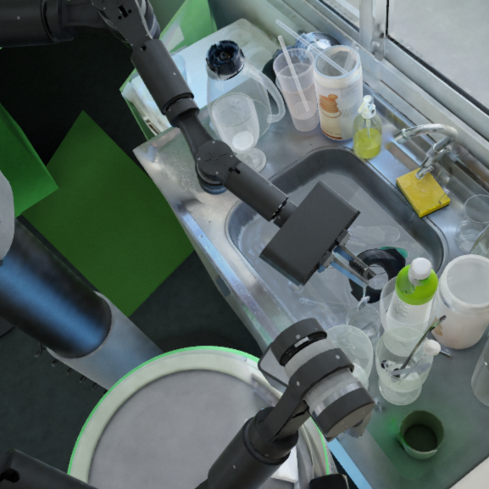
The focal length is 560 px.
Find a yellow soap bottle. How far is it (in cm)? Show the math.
Position in the image: (365, 123)
Opposite edges: (352, 126), (382, 126)
Size in pixels = 382 - 352 = 30 px
Real size: about 6.3 cm
Distance = focal length * real size / size in pixels = 560 * 6.3 / 30 = 117.6 cm
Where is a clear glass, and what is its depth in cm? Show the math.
Position in the image: (232, 118)
Opposite edges: (221, 138), (259, 128)
Size in pixels = sqrt((259 - 221)^2 + (138 - 128)^2) = 39 px
Real size: about 8.6 cm
Distance = focal length * real size / size in pixels = 560 * 8.6 / 39 = 123.5 cm
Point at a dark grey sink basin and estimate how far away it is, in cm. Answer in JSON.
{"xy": [414, 227], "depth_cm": 123.0}
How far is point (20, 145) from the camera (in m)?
2.314
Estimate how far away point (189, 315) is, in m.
2.188
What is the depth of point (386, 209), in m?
1.297
